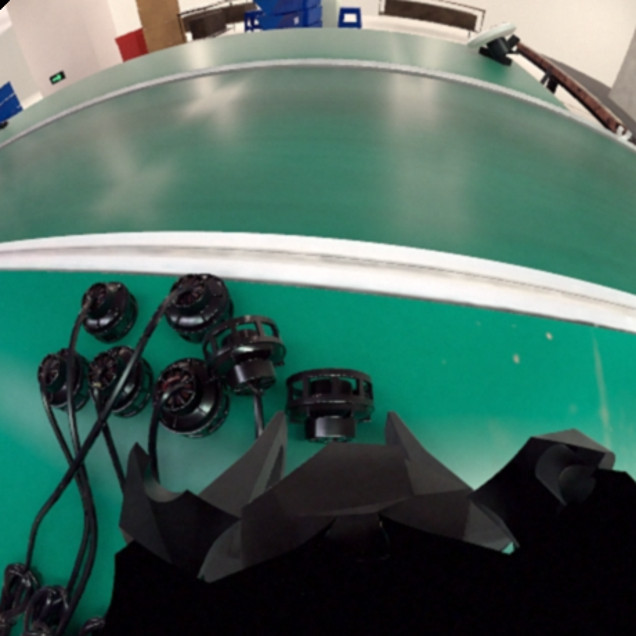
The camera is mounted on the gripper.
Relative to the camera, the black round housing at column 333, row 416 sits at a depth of 12 centimeters.
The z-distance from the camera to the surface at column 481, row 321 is 17 centimeters.
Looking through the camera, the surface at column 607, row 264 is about 20 centimeters away.
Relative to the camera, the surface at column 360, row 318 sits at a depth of 17 centimeters.
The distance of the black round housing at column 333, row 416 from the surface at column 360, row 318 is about 7 centimeters.
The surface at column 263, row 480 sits 9 centimeters from the camera.
